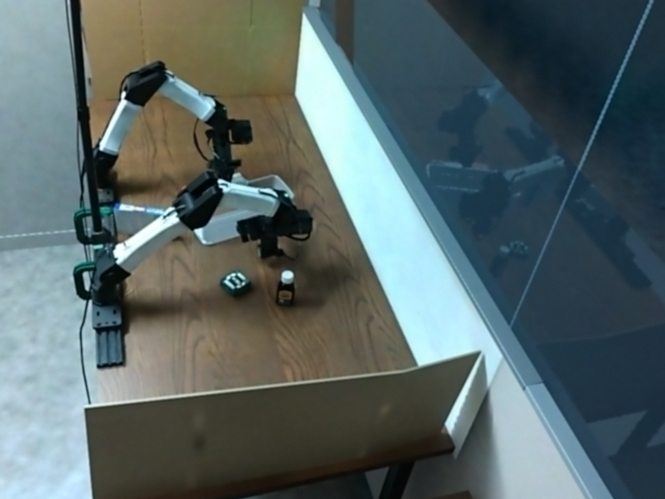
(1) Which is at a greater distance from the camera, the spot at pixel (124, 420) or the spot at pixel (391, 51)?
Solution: the spot at pixel (391, 51)
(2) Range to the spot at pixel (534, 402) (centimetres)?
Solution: 126 cm
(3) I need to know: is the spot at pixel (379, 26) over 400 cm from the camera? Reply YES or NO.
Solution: NO
